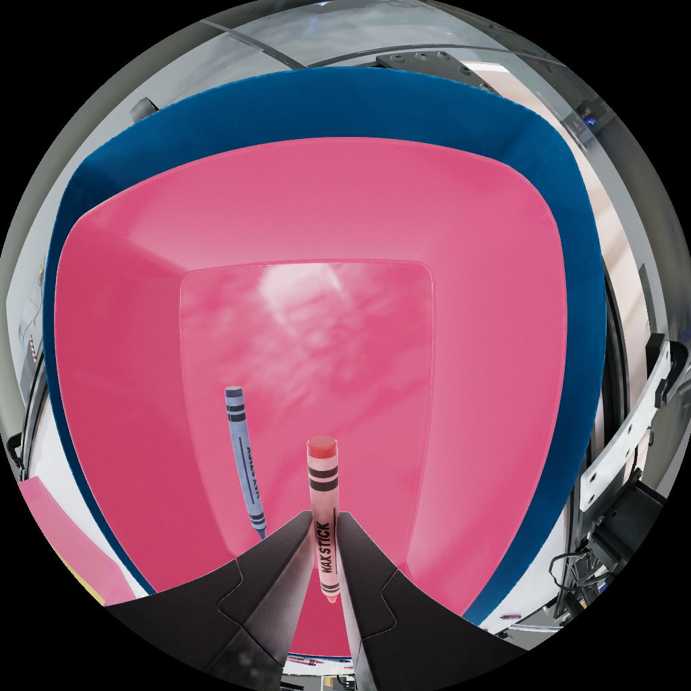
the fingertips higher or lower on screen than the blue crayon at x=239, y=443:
lower
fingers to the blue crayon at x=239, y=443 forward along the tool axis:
27 mm
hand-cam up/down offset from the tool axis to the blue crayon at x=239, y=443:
12 mm up
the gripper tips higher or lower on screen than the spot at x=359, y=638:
higher
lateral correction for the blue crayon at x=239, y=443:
left
